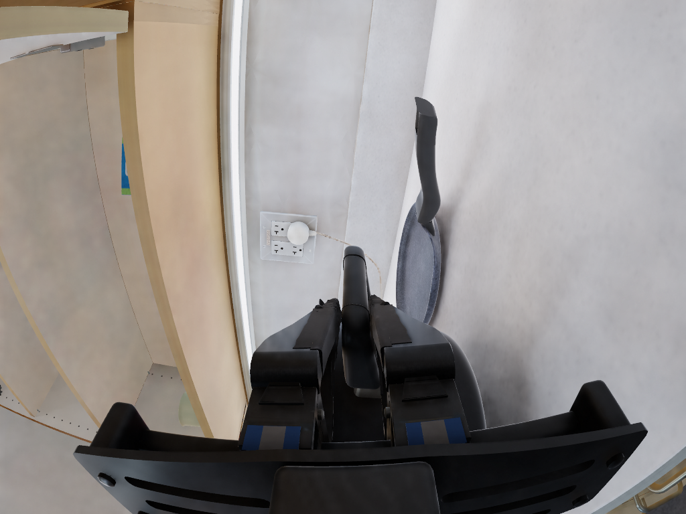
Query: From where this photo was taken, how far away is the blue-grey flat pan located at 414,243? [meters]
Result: Approx. 0.549 m.
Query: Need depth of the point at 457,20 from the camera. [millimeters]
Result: Approx. 377 mm.
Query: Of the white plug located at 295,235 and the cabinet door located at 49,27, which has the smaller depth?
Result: The cabinet door.
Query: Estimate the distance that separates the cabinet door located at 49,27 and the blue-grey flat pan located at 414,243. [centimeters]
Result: Approx. 52.2 cm.
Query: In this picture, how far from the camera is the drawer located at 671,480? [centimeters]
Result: Approx. 14.0 cm.
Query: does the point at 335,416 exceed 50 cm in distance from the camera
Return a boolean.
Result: False
